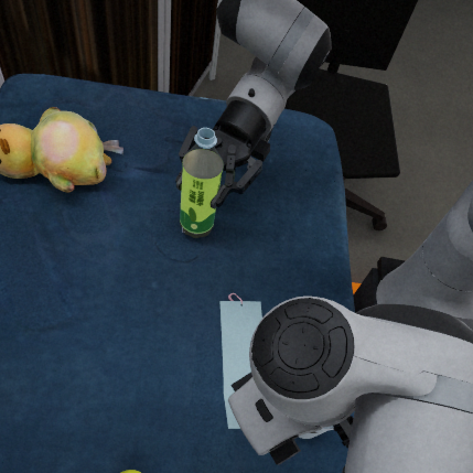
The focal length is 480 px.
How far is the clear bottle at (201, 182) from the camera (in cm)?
74.5
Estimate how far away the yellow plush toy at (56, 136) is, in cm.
81.2
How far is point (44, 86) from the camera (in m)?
1.01
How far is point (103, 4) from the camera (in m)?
1.35
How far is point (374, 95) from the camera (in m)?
1.62
